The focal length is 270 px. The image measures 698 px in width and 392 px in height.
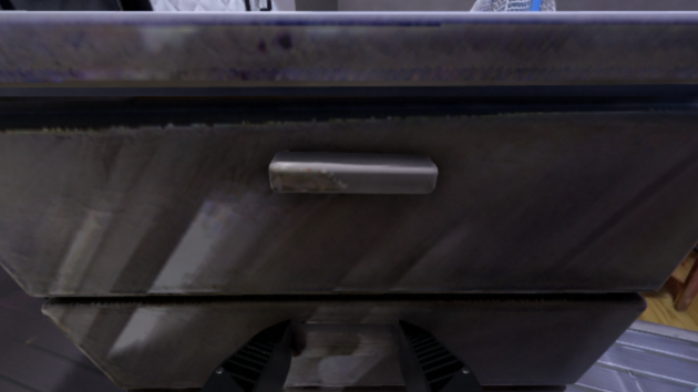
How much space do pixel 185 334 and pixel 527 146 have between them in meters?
0.21

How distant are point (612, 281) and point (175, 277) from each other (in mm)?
234

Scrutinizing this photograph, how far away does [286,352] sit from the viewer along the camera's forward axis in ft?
0.50

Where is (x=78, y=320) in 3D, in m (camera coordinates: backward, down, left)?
(-0.165, 0.074, 0.161)

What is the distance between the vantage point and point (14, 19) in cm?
7.7

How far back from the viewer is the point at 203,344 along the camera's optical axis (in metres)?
0.18

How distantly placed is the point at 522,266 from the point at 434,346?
0.200ft

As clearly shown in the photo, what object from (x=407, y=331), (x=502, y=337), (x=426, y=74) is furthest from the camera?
(x=502, y=337)

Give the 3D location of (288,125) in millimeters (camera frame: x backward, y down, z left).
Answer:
(-104, -27, 23)

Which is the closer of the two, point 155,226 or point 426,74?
point 426,74

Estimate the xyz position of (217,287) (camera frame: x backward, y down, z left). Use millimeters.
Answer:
(-151, 50, 72)

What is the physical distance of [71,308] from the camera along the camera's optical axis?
16.1 centimetres

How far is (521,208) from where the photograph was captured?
0.401 ft

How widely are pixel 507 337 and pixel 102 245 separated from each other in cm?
23.4

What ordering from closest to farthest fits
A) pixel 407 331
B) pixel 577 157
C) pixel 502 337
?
pixel 577 157, pixel 407 331, pixel 502 337

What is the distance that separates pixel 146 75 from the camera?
0.278 feet

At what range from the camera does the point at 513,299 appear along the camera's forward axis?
15.8 cm

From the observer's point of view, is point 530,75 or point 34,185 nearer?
point 530,75

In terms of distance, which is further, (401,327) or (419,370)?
(401,327)

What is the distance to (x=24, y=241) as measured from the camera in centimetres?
13.4

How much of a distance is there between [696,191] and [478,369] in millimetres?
160

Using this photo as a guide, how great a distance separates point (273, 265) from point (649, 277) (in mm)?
199

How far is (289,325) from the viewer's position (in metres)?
0.16
